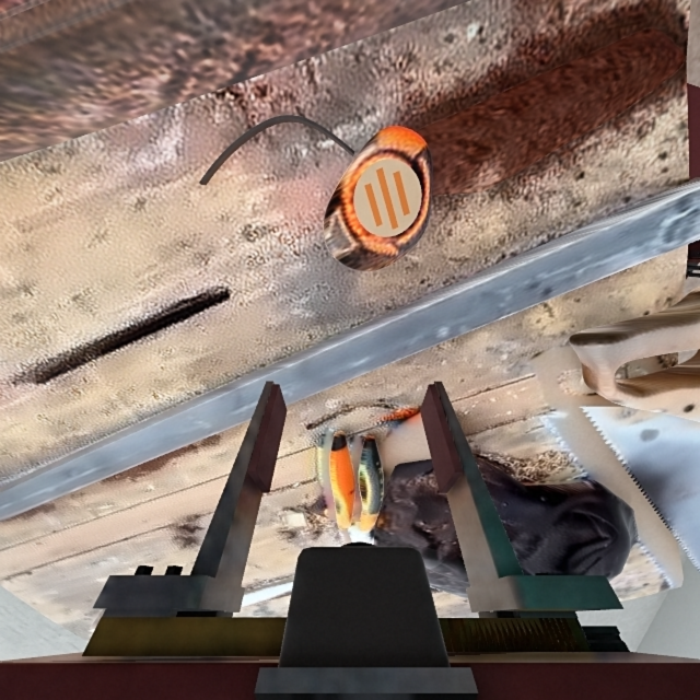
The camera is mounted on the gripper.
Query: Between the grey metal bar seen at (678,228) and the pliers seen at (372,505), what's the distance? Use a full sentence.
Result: A string stretched from the grey metal bar seen at (678,228) to the pliers seen at (372,505) would measure 34.3 centimeters.
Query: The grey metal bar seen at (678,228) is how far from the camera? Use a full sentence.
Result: Seen from the camera, the grey metal bar seen at (678,228) lies at a depth of 16.9 centimeters.
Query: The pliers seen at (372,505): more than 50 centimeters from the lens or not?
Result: no
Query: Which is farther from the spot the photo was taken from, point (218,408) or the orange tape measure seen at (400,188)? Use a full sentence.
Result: Between point (218,408) and the orange tape measure seen at (400,188), the more distant from the lens is point (218,408).
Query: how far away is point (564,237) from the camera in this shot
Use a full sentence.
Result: Point (564,237) sits 18.8 centimeters from the camera.
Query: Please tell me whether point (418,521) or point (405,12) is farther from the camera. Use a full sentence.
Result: For point (418,521) versus point (405,12), the deeper object is point (418,521).
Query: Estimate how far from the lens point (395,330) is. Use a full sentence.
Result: The picture puts point (395,330) at a depth of 20.0 centimeters.
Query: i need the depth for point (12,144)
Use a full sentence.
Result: From where the picture was taken, point (12,144) is about 16.9 centimeters away.
